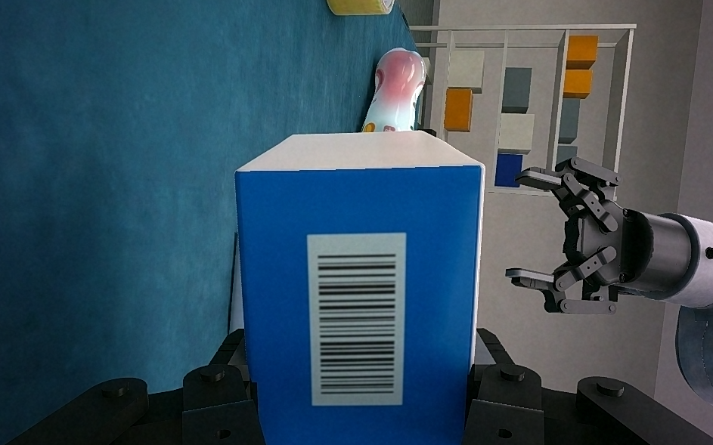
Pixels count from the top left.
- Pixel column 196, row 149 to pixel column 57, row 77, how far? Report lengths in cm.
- About 10.3 cm apart.
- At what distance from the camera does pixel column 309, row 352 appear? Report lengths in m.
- Approximately 0.115 m.
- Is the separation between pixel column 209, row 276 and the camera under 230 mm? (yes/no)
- no
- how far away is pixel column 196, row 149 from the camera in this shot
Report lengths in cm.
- About 30.2 cm.
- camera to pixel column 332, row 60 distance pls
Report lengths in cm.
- Roughly 52.6 cm.
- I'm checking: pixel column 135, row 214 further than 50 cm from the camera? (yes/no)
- no
